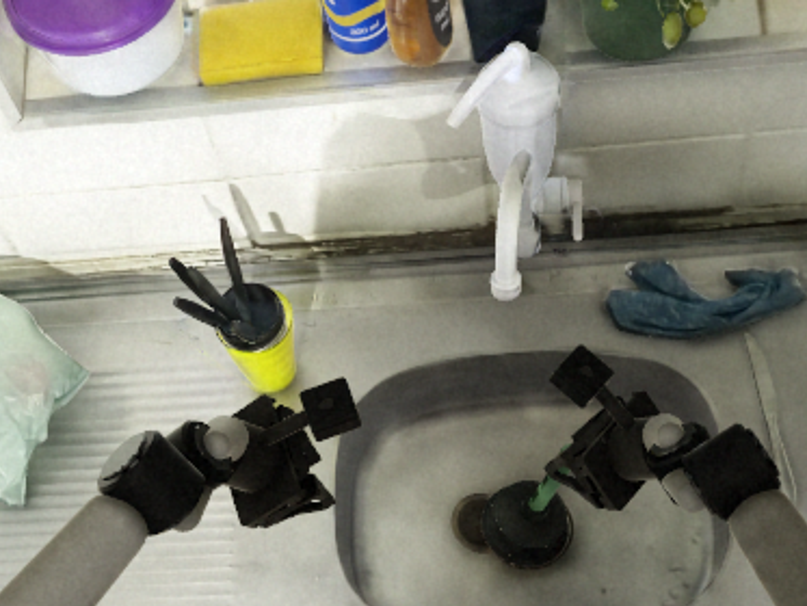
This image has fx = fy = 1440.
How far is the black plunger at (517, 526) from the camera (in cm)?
152.3
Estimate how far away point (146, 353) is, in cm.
157.4
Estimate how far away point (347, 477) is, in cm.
154.7
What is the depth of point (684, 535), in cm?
152.2
